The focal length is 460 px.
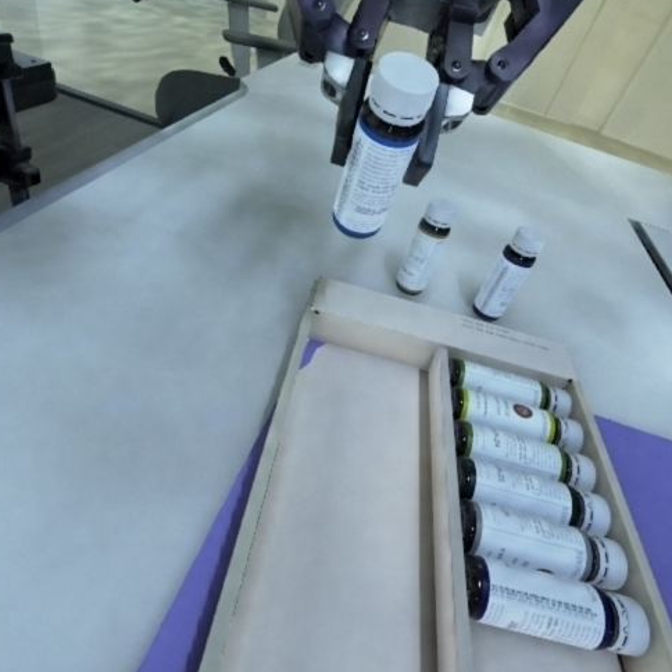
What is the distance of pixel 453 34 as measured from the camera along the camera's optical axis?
17.5cm

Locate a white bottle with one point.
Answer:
(361, 211)

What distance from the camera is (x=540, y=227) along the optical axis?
53.2 centimetres

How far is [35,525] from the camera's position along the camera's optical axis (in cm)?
19.4

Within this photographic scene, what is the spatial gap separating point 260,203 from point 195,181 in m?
0.06

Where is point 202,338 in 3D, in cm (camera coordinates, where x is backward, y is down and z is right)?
(-28.5, 0.1, -8.3)

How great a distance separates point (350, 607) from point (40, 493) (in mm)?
139

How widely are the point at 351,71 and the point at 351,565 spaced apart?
0.680 feet

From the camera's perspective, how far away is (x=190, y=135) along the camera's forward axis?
1.588ft

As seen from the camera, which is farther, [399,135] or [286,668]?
[286,668]

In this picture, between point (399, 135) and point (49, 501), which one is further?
point (49, 501)

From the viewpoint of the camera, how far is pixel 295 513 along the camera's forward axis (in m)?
0.22

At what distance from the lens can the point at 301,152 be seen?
0.52 meters

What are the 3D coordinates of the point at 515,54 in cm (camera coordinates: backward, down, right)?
(-17.7, -11.4, 7.3)

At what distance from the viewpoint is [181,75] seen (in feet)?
4.85

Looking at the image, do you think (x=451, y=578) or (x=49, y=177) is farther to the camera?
(x=49, y=177)

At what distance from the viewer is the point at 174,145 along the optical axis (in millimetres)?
459

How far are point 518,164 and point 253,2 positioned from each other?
4.290 ft
